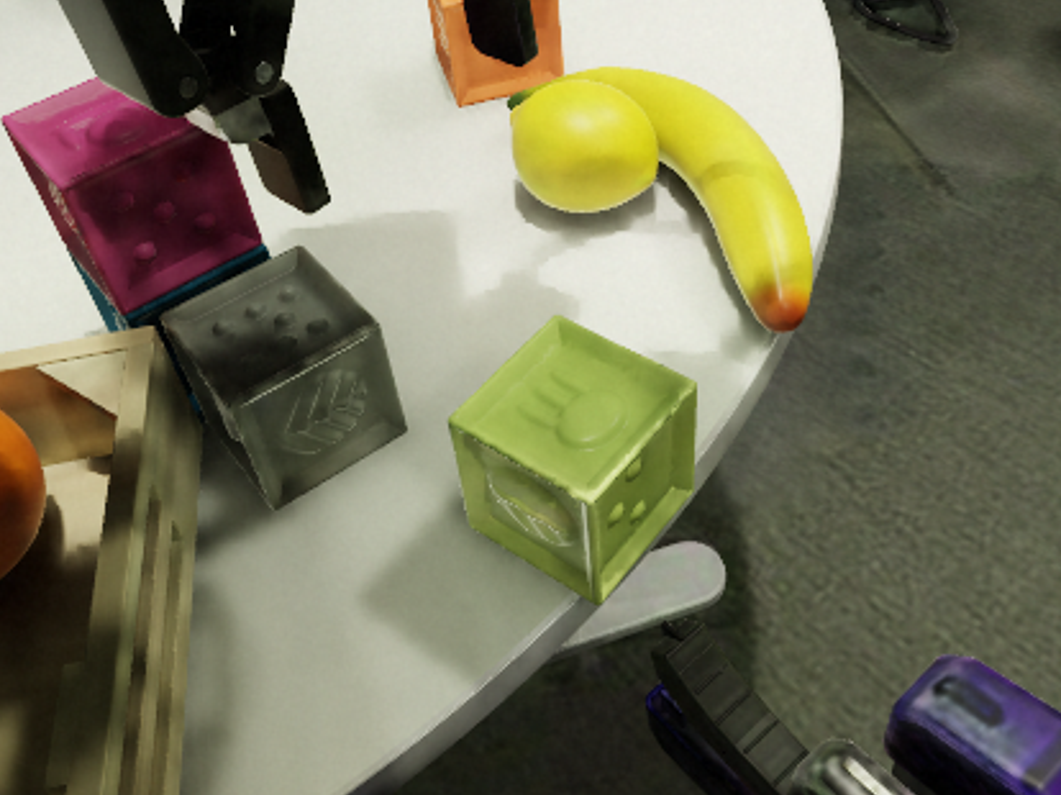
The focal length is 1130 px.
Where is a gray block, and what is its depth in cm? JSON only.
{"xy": [267, 388], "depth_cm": 34.9}
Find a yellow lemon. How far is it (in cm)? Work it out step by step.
Position in the image: (588, 165)
Endpoints: (509, 146), (657, 146)
Apparent size = 657 - 509 = 148 px
Physical size ~ 6.0 cm
Depth = focal length * physical size / apparent size = 1130 * 6.0 / 148 = 45.8 cm
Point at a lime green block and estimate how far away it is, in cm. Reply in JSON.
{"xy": [539, 475], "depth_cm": 31.6}
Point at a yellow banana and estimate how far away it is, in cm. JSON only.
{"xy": [708, 126], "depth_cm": 45.5}
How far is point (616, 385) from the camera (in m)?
0.342
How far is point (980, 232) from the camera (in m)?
1.562
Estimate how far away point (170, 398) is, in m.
0.375
